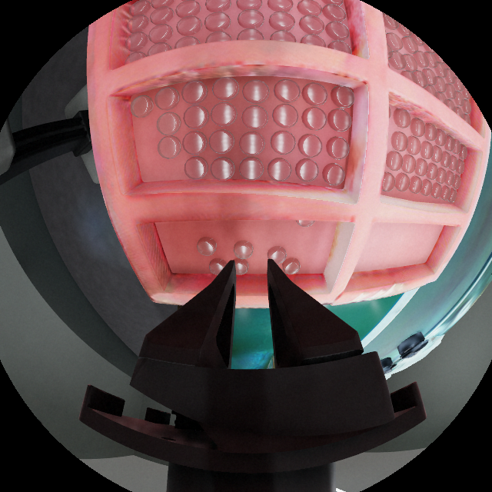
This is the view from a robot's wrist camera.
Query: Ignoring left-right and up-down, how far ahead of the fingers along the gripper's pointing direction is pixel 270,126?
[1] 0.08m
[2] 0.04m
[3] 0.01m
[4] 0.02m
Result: [4] 0.02m
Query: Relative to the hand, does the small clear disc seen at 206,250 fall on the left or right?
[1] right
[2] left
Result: [2] left
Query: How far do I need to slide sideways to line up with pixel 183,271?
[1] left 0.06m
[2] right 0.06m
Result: [1] left 0.06m
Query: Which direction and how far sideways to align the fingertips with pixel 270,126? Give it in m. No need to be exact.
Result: Right 0.01m.
